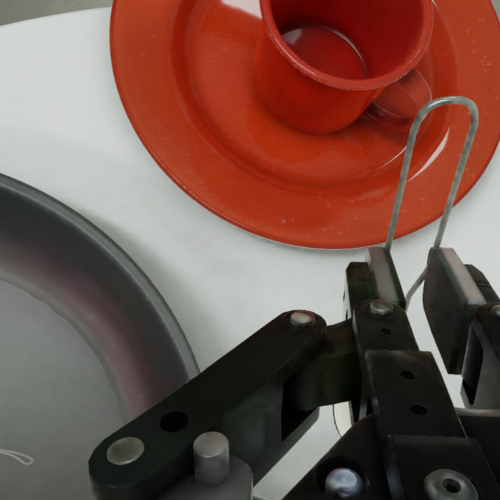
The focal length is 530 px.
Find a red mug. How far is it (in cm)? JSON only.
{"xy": [304, 59], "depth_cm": 34.6}
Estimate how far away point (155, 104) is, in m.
0.310
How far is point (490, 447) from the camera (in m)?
0.086
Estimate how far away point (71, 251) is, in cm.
27.2
